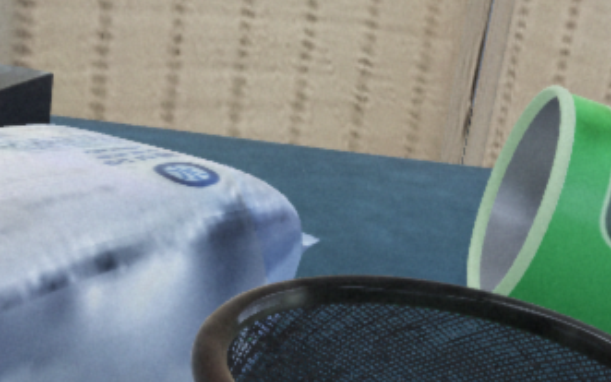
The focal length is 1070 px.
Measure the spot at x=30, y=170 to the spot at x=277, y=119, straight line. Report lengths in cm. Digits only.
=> 62.6
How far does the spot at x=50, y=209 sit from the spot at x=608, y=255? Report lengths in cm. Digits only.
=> 13.9
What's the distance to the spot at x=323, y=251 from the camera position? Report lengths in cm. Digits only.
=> 50.4
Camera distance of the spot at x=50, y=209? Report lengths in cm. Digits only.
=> 25.8
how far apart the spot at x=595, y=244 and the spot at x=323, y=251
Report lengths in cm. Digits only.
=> 23.9
